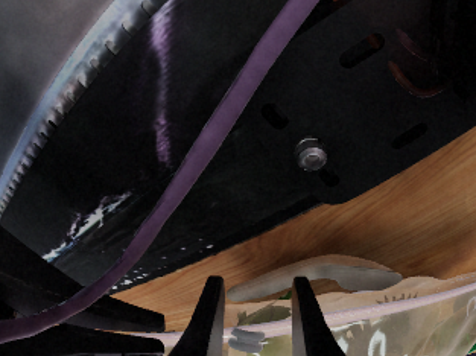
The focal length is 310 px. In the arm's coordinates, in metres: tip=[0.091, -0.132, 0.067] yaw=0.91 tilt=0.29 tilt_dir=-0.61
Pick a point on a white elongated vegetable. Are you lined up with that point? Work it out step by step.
White elongated vegetable: pixel (345, 270)
Going straight down, the gripper lands at: (257, 206)
Offset right in the image ≈ 0.048 m
Offset up in the image ≈ -0.031 m
Image right, in the arm's axes = (cos(yaw), sin(yaw)) = (cos(0.91), sin(0.91)) = (0.614, 0.790)
Image up, in the arm's axes = (-sin(yaw), cos(yaw)) = (-0.790, 0.614)
Move = offset right * image right + offset up * image up = 0.048 * (0.614, 0.790) + (-0.031) * (-0.790, 0.614) = (0.054, 0.019) m
Target = tip + move = (0.091, -0.132) + (0.054, 0.019) = (0.145, -0.113) m
Distance to move = sqrt(0.054^2 + 0.019^2) = 0.057 m
Lined up (within 0.02 m)? 0.057 >= 0.02, so no
